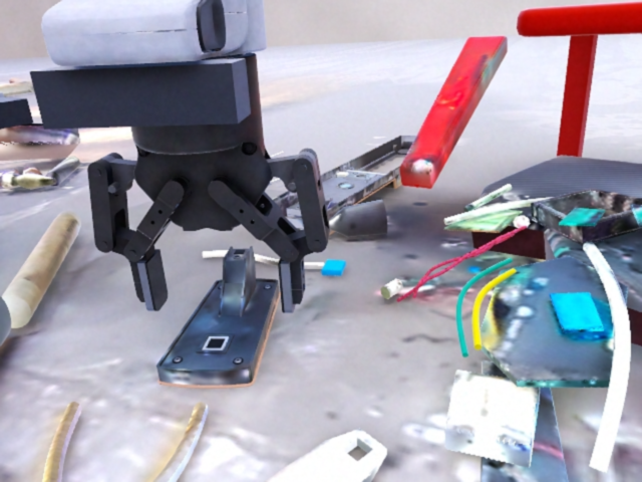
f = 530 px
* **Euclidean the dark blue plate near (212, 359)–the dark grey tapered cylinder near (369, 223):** 9 inches
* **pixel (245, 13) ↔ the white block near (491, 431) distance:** 9 inches
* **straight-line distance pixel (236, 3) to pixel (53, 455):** 9 inches
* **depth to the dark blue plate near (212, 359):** 13 inches
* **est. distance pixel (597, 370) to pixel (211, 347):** 9 inches
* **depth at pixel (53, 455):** 10 inches
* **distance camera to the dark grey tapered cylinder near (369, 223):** 19 inches
